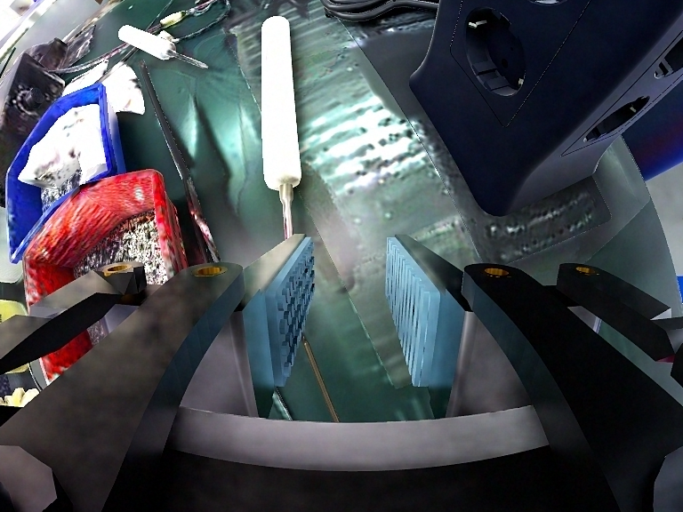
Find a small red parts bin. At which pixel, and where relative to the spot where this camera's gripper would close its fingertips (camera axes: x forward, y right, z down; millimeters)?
(133, 188), offset (30, -118, -41)

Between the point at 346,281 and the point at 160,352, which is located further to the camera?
the point at 346,281

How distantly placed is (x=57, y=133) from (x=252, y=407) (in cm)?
26.0

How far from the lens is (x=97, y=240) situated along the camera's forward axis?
16.9 cm

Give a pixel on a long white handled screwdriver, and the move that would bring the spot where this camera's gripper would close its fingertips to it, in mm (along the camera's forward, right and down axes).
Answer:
(288, 170), offset (38, -30, -47)

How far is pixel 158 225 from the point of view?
13.6 centimetres

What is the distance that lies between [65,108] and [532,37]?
29.8 cm

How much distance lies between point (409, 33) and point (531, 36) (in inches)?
5.38

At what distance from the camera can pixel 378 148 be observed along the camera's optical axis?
0.166m

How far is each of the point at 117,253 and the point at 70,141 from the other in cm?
10.2

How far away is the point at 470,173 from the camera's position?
0.152 metres

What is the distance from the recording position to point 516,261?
14.9 centimetres

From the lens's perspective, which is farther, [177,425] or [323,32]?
[323,32]

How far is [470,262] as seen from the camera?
0.152 meters

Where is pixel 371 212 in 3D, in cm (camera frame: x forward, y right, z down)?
(16.2, 1.6, -2.3)

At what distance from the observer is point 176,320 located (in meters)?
0.029

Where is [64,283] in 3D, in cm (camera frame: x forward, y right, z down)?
(16.0, -19.5, 1.9)

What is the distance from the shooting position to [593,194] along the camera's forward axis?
0.147 metres
